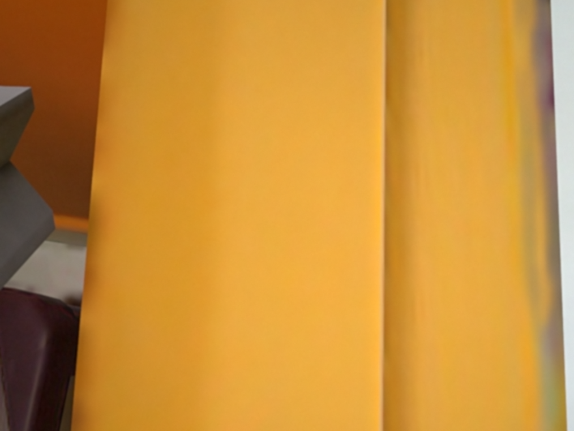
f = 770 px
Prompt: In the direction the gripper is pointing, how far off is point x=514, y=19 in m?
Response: 0.01 m along the approach axis.

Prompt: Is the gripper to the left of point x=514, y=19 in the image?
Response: yes

